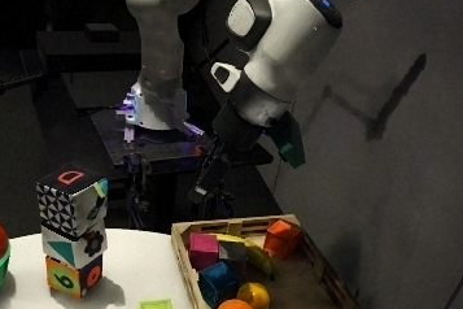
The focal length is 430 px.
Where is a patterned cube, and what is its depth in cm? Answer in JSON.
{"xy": [64, 247], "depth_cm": 70.3}
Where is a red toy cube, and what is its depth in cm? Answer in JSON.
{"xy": [284, 235], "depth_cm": 89.1}
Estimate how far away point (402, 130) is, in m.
1.39
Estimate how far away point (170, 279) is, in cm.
82.9
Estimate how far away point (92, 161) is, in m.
1.09
